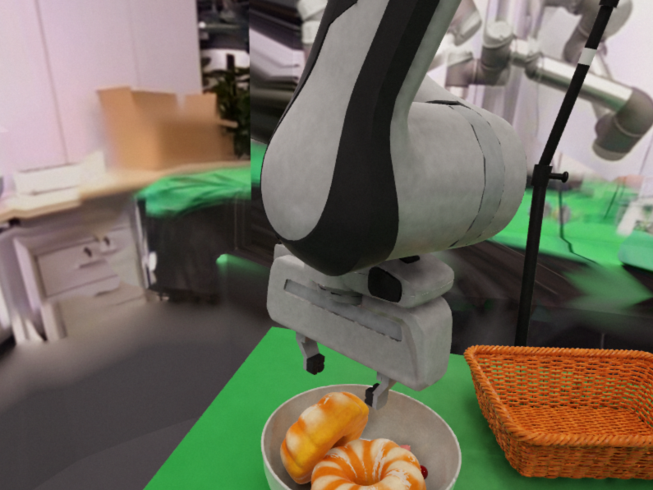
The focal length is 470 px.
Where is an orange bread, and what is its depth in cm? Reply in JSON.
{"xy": [328, 418], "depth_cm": 46.8}
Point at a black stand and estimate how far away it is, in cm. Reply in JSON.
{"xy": [590, 48], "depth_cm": 81.0}
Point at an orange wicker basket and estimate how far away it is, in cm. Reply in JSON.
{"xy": [575, 455], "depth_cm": 53.5}
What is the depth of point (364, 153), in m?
0.22
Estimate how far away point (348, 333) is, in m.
0.43
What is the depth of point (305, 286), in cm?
45.4
